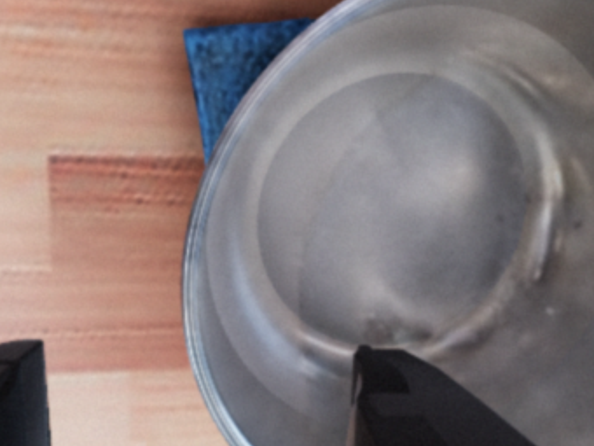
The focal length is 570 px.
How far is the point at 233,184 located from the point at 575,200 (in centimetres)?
9.2

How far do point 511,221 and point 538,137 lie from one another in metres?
0.024

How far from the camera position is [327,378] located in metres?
0.158

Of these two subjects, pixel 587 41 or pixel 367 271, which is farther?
pixel 367 271

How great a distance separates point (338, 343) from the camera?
162mm

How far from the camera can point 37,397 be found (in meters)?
0.075

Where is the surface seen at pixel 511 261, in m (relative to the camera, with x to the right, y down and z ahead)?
(0.060, 0.010, 0.168)

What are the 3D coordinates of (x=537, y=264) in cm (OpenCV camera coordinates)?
(6.7, 1.1, 16.7)

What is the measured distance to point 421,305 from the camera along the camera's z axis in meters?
0.165

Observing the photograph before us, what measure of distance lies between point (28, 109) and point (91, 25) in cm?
2.6

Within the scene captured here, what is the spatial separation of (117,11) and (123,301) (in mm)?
75

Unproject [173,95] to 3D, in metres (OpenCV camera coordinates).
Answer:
(-0.031, -0.032, 0.140)

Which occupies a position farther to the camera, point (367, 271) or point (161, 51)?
point (367, 271)

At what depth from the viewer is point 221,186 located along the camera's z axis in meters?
0.130

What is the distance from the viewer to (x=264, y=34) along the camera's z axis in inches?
5.34

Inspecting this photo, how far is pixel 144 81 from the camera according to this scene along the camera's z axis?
5.41 inches

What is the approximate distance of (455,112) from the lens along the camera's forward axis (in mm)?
151

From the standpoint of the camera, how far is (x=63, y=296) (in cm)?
14.8

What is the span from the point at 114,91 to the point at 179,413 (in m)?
0.093

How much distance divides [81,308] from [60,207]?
2.8cm
